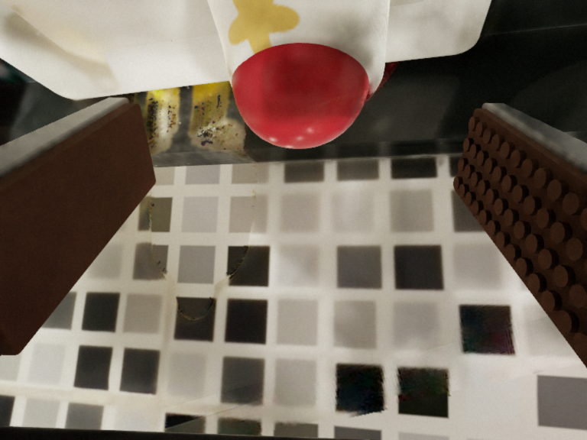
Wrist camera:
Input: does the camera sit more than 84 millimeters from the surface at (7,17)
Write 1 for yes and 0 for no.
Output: 1
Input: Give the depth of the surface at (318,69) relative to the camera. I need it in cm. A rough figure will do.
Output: approximately 12 centimeters
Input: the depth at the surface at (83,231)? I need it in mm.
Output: approximately 63 millimeters
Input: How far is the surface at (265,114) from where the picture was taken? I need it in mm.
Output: approximately 126 millimeters
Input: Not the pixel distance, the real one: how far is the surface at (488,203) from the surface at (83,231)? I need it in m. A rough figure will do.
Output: approximately 0.08 meters
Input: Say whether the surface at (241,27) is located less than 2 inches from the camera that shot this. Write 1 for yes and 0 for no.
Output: 0
